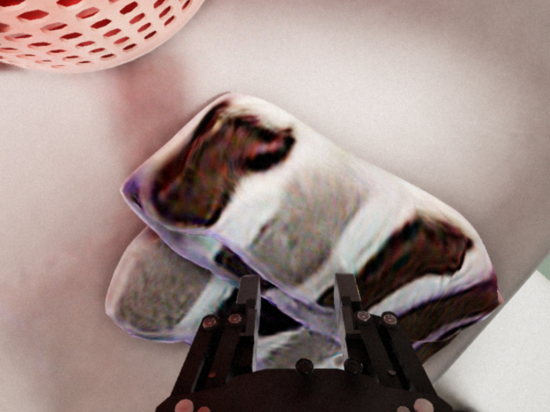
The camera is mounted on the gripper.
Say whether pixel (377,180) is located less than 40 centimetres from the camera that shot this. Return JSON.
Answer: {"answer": true}
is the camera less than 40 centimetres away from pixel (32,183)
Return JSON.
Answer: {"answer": true}
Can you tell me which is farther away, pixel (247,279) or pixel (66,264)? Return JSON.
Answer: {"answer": "pixel (66,264)"}
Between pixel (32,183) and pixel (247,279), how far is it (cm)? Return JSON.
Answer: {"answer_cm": 15.4}
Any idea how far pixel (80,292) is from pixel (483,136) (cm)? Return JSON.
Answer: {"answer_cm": 26.8}
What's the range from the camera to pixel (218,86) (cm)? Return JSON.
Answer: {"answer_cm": 23.8}
